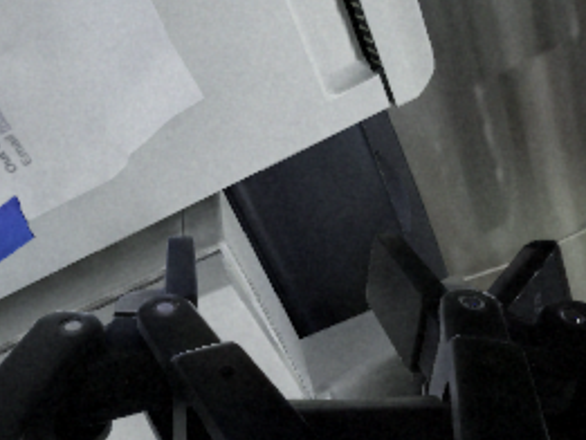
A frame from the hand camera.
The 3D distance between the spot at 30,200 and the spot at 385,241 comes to 20.3 cm.
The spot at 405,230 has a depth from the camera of 57.1 cm.
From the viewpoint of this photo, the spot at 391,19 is 29.3 cm away.
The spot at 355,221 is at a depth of 51.9 cm.
